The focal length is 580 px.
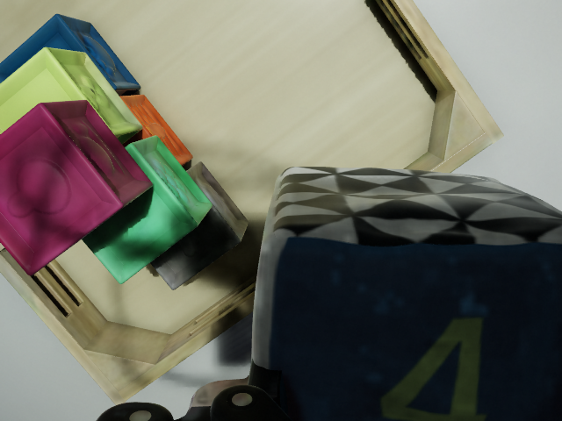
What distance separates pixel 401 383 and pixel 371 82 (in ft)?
0.935

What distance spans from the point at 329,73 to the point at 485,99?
106 mm

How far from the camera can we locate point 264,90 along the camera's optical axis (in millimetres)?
387

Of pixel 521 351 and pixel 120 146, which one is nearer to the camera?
pixel 521 351

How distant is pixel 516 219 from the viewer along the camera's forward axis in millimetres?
133

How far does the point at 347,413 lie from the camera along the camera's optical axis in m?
0.132

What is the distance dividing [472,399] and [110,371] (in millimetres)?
305

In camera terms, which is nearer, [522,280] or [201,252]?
[522,280]

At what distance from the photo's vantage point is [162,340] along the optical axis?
1.361 feet

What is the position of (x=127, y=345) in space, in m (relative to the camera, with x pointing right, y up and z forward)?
(-0.105, -0.092, 0.398)

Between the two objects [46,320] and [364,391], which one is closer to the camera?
[364,391]

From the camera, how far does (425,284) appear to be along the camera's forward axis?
122mm

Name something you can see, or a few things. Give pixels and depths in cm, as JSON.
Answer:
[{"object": "magenta block", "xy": [82, 162], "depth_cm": 24.0}]

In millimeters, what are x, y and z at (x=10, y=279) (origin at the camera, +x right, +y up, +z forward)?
(-173, -44, 371)

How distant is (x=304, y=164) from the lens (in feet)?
1.300

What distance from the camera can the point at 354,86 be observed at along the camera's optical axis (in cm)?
38.4

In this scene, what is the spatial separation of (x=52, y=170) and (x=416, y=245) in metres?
0.174

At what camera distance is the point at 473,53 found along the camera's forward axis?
1.255ft
